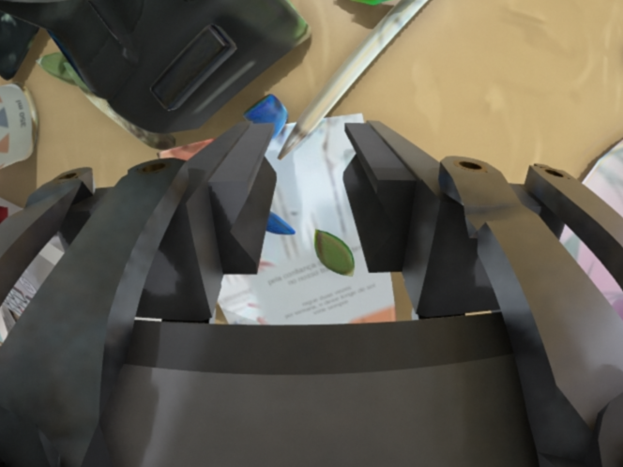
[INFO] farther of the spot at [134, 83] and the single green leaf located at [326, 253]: single green leaf located at [326, 253]
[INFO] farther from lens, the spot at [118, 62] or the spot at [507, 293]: spot at [118, 62]
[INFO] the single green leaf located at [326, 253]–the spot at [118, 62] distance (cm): 12.9
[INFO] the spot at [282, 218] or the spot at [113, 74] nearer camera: spot at [113, 74]
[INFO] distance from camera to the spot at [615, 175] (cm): 11.9
